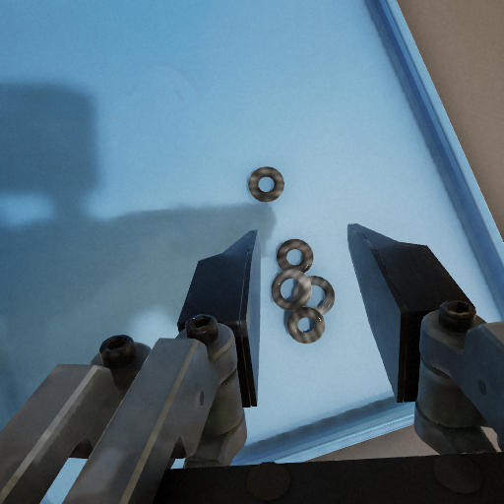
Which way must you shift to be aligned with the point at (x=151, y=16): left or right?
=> Left
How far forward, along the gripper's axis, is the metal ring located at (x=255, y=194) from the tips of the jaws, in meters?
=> 0.046 m
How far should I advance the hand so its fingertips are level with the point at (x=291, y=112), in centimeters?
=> 6.6 cm
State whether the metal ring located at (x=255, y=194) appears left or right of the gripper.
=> Left
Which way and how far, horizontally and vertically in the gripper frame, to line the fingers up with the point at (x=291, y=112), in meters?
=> Left: 0.002 m, then up: 0.027 m
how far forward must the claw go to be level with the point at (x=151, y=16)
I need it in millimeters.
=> 91 mm
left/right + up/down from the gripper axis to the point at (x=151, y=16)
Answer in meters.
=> Left: 0.063 m, then up: 0.064 m
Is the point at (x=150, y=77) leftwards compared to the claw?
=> Yes
